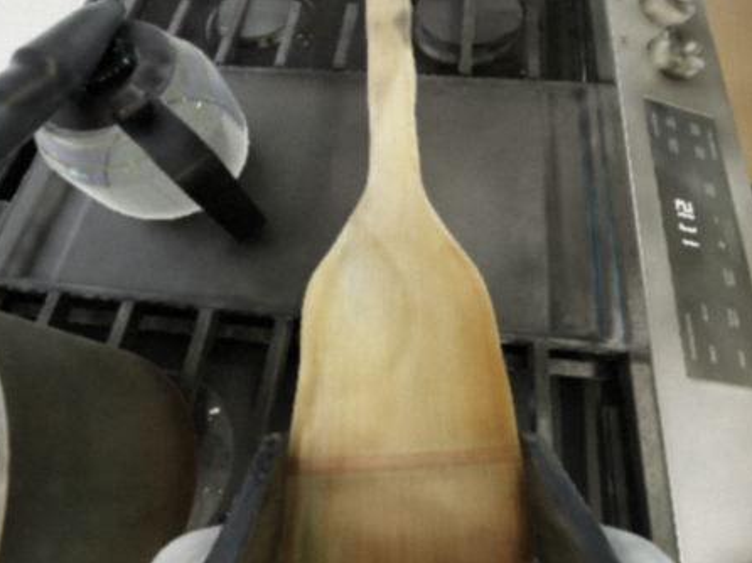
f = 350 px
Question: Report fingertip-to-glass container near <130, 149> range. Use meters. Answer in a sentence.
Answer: Measured at the fingertips, my distance to the glass container near <130, 149> is 0.225 meters.

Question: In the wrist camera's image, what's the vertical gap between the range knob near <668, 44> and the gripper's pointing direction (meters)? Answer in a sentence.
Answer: According to the wrist camera, the range knob near <668, 44> sits relative to the claw's center line at 0.188 meters up.

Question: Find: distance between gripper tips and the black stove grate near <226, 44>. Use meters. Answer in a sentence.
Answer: From the fingertips, the distance to the black stove grate near <226, 44> comes to 0.394 meters.

